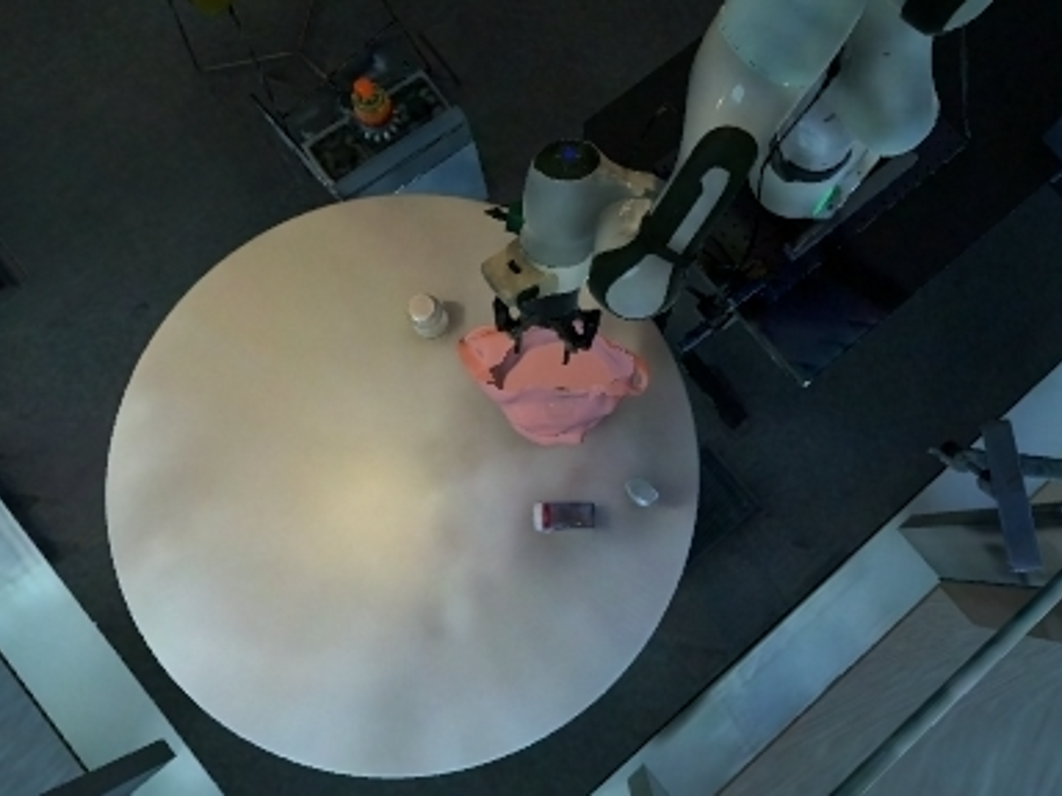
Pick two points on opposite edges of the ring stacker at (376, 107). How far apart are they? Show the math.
Real size ≈ 13.6 cm
Edge pixels: (376, 86), (376, 140)
Apparent size = 140 − 86 = 54 px
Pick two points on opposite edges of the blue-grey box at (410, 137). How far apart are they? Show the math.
Real size ≈ 42.1 cm
Edge pixels: (304, 161), (469, 125)
Apparent size = √((469 − 304)² + (161 − 125)²) = 169 px
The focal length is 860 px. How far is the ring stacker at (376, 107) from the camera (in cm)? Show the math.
Depth = focal length × real size ÷ apparent size = 860 × 13.6 ÷ 54 = 216.6 cm
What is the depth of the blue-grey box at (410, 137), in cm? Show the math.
Depth = focal length × real size ÷ apparent size = 860 × 42.1 ÷ 169 = 214.2 cm
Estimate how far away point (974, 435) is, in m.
2.49
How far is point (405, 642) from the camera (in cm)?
129.4
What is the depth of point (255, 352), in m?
1.35
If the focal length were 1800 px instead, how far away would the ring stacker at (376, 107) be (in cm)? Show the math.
Depth = focal length × real size ÷ apparent size = 1800 × 13.6 ÷ 54 = 453.3 cm
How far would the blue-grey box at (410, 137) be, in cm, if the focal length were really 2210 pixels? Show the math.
Depth = focal length × real size ÷ apparent size = 2210 × 42.1 ÷ 169 = 550.5 cm
